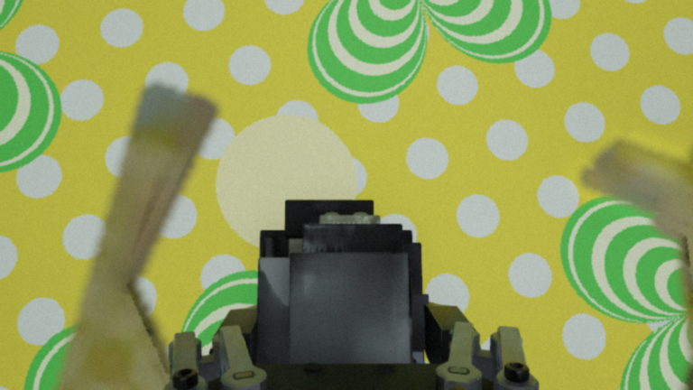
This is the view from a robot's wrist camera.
1. The point at [516, 320] further away than the point at [339, 233]? (yes/no)
Yes
2. Who's farther from the camera here, the point at [254, 120] or the point at [338, 274]?
point at [254, 120]
3. please estimate depth for the point at [271, 164]
[mm] Leave out the unit.
295
4. i need the depth for the point at [362, 369]
[mm] Leave out the unit.
135
5. If I'm looking through this camera, how far away is the point at [111, 384] (mm)? Leave out the unit.
271
6. What is the distance between the point at [338, 274] and the point at [516, 320], measured point to point (mm)? Leave out the unit.
156
